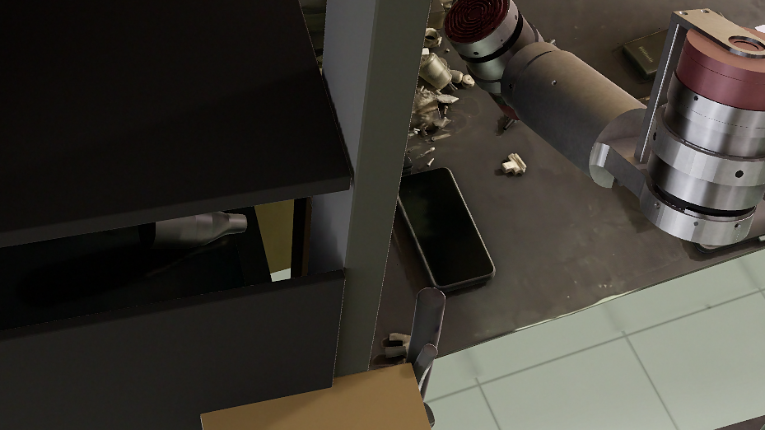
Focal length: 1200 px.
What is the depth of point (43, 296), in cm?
145.5
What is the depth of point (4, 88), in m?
0.988
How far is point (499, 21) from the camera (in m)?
1.161
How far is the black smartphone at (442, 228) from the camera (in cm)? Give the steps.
Actual size ≈ 8.1 cm
Endpoints: (412, 242), (471, 217)
Apparent size = √((471 − 412)² + (242 − 217)²) = 64 px
Distance = focal length × actual size ÷ apparent size = 1200 × 8.1 ÷ 64 = 151.9 cm
